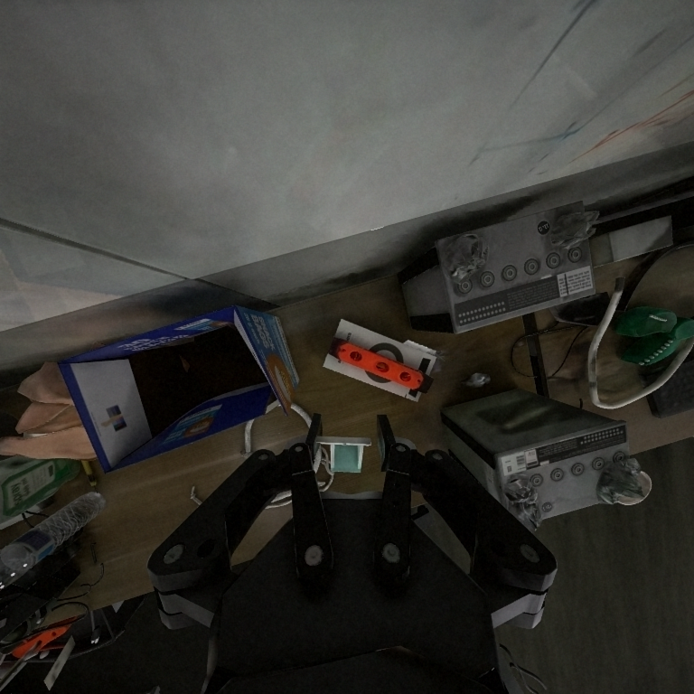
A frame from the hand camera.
Along where the gripper points, the separation between its tips and the blue box near <111, 388> is 136 mm.
Counting only the direction the gripper points, the white product box near <379, 346> is ahead of the jaw tips by 302 mm.
Right now, the grey case near <501, 285> is 312 mm from the gripper tips.
For alignment with the blue box near <111, 388>, the direction of travel is left.
Horizontally, the white product box near <379, 346> is offset from the gripper to the right.
